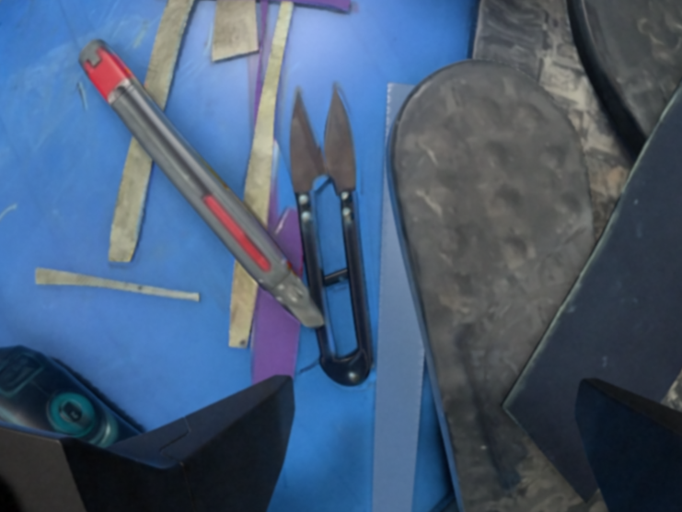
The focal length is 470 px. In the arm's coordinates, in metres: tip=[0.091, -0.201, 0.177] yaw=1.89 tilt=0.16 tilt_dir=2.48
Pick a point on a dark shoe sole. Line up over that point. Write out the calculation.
Dark shoe sole: pixel (476, 273)
Going straight down, the gripper lands at: (398, 319)
Offset right in the image: about 0.024 m
Offset up in the image: about 0.022 m
Image right, in the arm's axes = (cos(yaw), sin(yaw)) = (cos(1.89), sin(1.89)) = (-0.314, 0.949)
Image up, in the arm's axes = (-sin(yaw), cos(yaw)) = (-0.949, -0.314)
Move = offset right * image right + offset up * image up = 0.024 * (-0.314, 0.949) + 0.022 * (-0.949, -0.314) = (-0.028, 0.016) m
Target = tip + move = (0.091, -0.201) + (-0.028, 0.016) = (0.063, -0.185) m
Distance to move = sqrt((-0.028)^2 + 0.016^2) = 0.032 m
Lined up before the move (within 0.02 m)? 0.032 >= 0.02, so no
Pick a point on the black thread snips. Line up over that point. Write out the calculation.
Black thread snips: pixel (309, 176)
Going straight down, the gripper lands at: (398, 319)
Offset right in the image: about -0.035 m
Offset up in the image: about 0.056 m
Image right, in the arm's axes = (cos(yaw), sin(yaw)) = (cos(1.89), sin(1.89)) = (-0.314, 0.949)
Image up, in the arm's axes = (-sin(yaw), cos(yaw)) = (-0.949, -0.314)
Move = offset right * image right + offset up * image up = -0.035 * (-0.314, 0.949) + 0.056 * (-0.949, -0.314) = (-0.042, -0.051) m
Target = tip + move = (0.091, -0.201) + (-0.042, -0.051) = (0.049, -0.252) m
Distance to move = sqrt((-0.042)^2 + (-0.051)^2) = 0.066 m
Lined up before the move (within 0.02 m)? 0.066 >= 0.02, so no
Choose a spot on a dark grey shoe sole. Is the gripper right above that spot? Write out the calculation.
Dark grey shoe sole: pixel (653, 29)
Going straight down, the gripper lands at: (398, 319)
Offset right in the image: about 0.102 m
Offset up in the image: about 0.125 m
Image right, in the arm's axes = (cos(yaw), sin(yaw)) = (cos(1.89), sin(1.89)) = (-0.314, 0.949)
Image up, in the arm's axes = (-sin(yaw), cos(yaw)) = (-0.949, -0.314)
Move = offset right * image right + offset up * image up = 0.102 * (-0.314, 0.949) + 0.125 * (-0.949, -0.314) = (-0.151, 0.058) m
Target = tip + move = (0.091, -0.201) + (-0.151, 0.058) = (-0.060, -0.143) m
Distance to move = sqrt((-0.151)^2 + 0.058^2) = 0.162 m
Lined up (within 0.02 m)? 0.162 >= 0.02, so no
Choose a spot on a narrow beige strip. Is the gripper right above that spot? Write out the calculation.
Narrow beige strip: pixel (260, 202)
Going straight down, the gripper lands at: (398, 319)
Offset right in the image: about -0.054 m
Offset up in the image: about 0.046 m
Image right, in the arm's axes = (cos(yaw), sin(yaw)) = (cos(1.89), sin(1.89)) = (-0.314, 0.949)
Image up, in the arm's axes = (-sin(yaw), cos(yaw)) = (-0.949, -0.314)
Move = offset right * image right + offset up * image up = -0.054 * (-0.314, 0.949) + 0.046 * (-0.949, -0.314) = (-0.027, -0.066) m
Target = tip + move = (0.091, -0.201) + (-0.027, -0.066) = (0.064, -0.267) m
Distance to move = sqrt((-0.027)^2 + (-0.066)^2) = 0.071 m
Lined up (within 0.02 m)? 0.071 >= 0.02, so no
